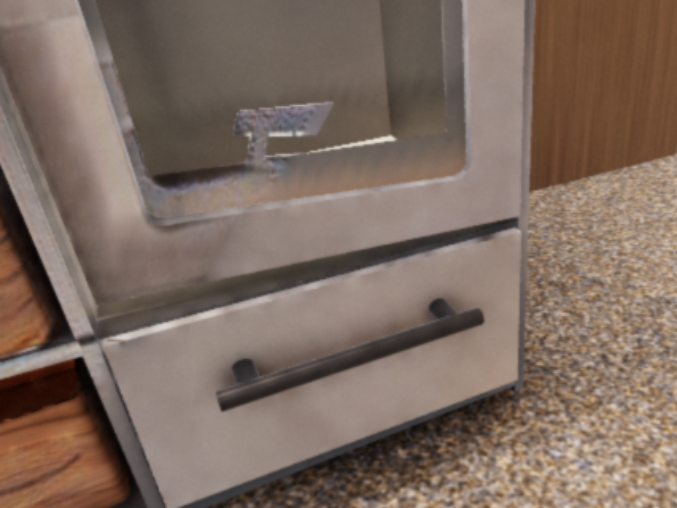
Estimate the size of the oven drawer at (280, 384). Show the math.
Actual size: about 31.2 cm
Edge pixels: (133, 425), (519, 320)
Size in pixels = sqrt((519 - 133)^2 + (425 - 320)^2) = 400 px
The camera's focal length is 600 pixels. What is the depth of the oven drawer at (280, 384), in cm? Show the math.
Depth = focal length * actual size / size in pixels = 600 * 31.2 / 400 = 46.8 cm
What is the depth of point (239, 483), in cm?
47.0
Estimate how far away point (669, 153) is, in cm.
110.5
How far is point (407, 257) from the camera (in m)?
0.455
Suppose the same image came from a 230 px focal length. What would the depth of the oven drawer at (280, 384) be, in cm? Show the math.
Depth = focal length * actual size / size in pixels = 230 * 31.2 / 400 = 17.9 cm
